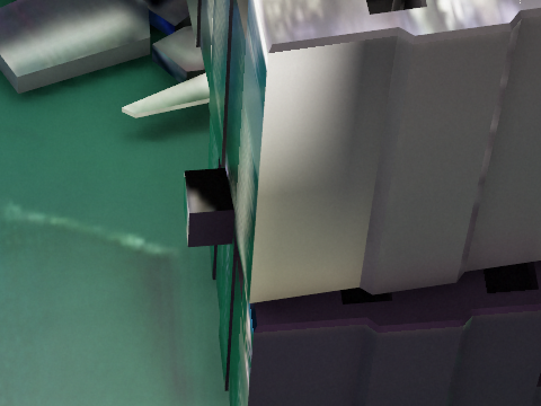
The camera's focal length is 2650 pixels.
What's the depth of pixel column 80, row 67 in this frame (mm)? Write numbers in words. eight hundred eighty-one millimetres
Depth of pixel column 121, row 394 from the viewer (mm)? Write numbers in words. eight hundred twenty-nine millimetres
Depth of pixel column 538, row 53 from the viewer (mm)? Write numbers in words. six hundred twenty millimetres
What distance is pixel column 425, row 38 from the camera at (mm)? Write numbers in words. six hundred millimetres
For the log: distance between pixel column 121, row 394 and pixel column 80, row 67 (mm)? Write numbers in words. one hundred nineteen millimetres
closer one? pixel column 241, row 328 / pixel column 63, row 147 pixel column 241, row 328
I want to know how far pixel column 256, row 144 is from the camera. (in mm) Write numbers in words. six hundred forty-two millimetres
